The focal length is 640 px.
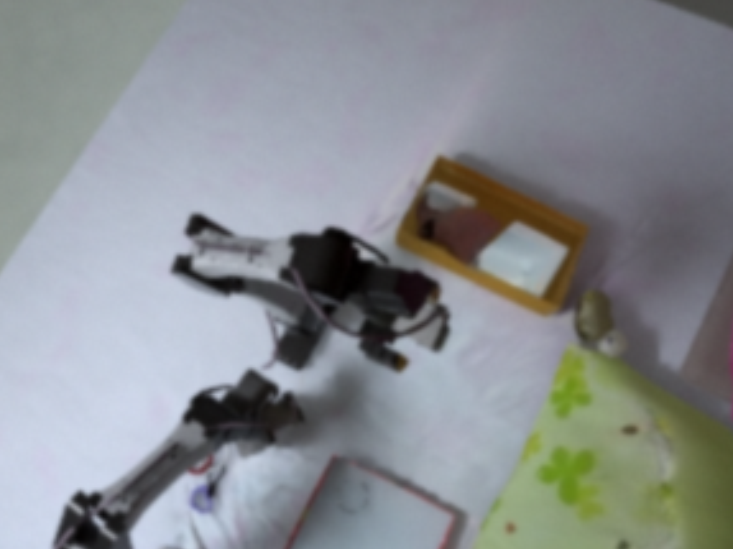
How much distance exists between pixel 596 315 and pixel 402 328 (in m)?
0.487

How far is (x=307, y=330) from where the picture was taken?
1226mm

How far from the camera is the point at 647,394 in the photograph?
111.6 cm

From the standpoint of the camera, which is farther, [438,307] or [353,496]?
[353,496]

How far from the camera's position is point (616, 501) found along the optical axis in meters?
1.027

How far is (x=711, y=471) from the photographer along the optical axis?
104.0 cm

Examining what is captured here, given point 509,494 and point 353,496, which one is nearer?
point 509,494

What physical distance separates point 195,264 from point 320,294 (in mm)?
208

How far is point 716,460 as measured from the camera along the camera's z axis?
1.052 meters

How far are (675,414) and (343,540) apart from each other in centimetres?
67.1

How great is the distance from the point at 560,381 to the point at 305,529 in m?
0.577

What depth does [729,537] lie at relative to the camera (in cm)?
99.8

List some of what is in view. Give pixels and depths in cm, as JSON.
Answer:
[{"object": "reddish-brown wrapping", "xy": [466, 223], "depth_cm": 130.7}, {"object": "white rectangular block", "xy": [522, 264], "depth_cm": 127.6}, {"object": "green floral cushion", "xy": [601, 545], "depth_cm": 100.7}]

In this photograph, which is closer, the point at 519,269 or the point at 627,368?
the point at 627,368

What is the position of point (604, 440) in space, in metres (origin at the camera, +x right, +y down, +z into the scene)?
(0.422, 0.295, 1.087)

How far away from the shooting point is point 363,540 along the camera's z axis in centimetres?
121.8

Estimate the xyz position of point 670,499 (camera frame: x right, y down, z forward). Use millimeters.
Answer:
(511, 378, 1011)

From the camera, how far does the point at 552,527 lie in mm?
1049
